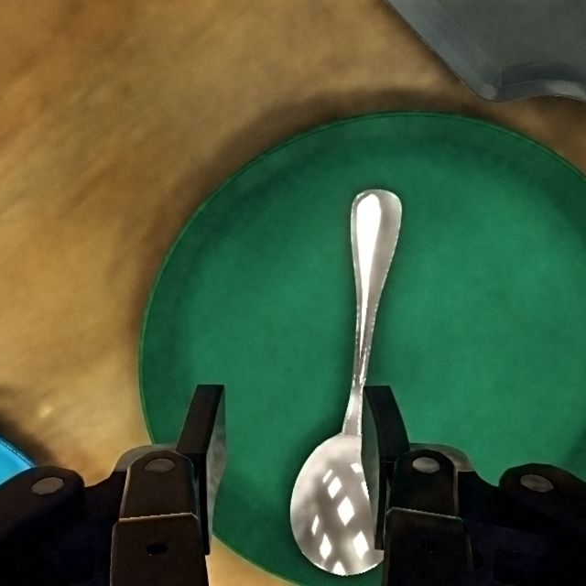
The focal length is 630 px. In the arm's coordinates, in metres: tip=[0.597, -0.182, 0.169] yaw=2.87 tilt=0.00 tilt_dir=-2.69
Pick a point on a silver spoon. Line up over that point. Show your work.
Silver spoon: at (321, 499)
Spot straight below the gripper: (292, 323)
Error right in the picture ~ 0.012 m
Error up in the picture ~ -0.072 m
Picture right, in the arm's axes = (cos(yaw), sin(yaw)) = (cos(2.87), sin(2.87)) = (-0.963, 0.268)
Picture up, in the arm's axes = (-sin(yaw), cos(yaw)) = (-0.268, -0.963)
Move = error right * picture right + error up * picture up = 0.012 * (-0.963, 0.268) + (-0.072) * (-0.268, -0.963) = (0.008, 0.073) m
New position = tip + move = (0.597, -0.182) + (0.008, 0.073) = (0.605, -0.109) m
Length of the move = sqrt(0.008**2 + 0.073**2) = 0.073 m
Already lined up (within 0.02 m)? 0.073 >= 0.02, so no
